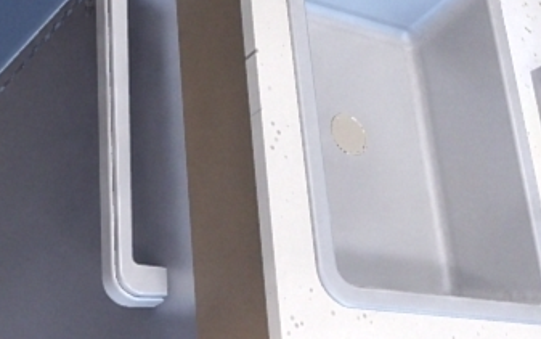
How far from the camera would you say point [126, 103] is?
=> Somewhere near 67.4 cm.
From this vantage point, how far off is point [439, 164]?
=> Close to 72.1 cm.
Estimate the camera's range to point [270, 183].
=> Estimated at 55.4 cm.
